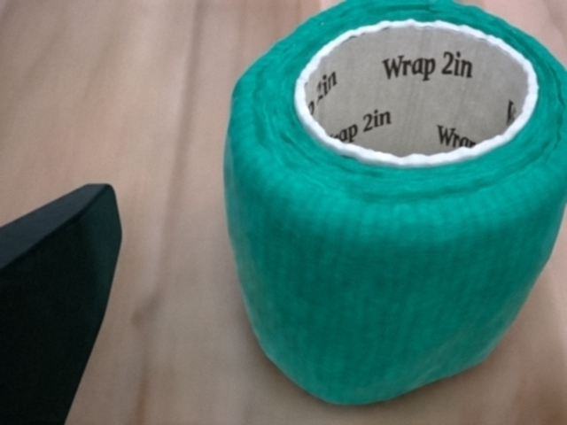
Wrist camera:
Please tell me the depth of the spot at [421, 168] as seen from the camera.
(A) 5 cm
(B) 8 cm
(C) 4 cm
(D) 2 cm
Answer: (B) 8 cm
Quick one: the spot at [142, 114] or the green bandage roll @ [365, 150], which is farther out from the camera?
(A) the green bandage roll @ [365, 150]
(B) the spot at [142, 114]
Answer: (B) the spot at [142, 114]
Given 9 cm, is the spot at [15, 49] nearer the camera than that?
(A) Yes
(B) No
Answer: (B) No
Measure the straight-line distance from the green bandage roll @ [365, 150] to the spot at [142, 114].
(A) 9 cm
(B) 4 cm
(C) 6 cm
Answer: (A) 9 cm
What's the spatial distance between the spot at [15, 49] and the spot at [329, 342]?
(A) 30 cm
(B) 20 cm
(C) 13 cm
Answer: (C) 13 cm
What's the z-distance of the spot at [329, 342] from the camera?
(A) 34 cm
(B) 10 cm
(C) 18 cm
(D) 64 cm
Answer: (B) 10 cm
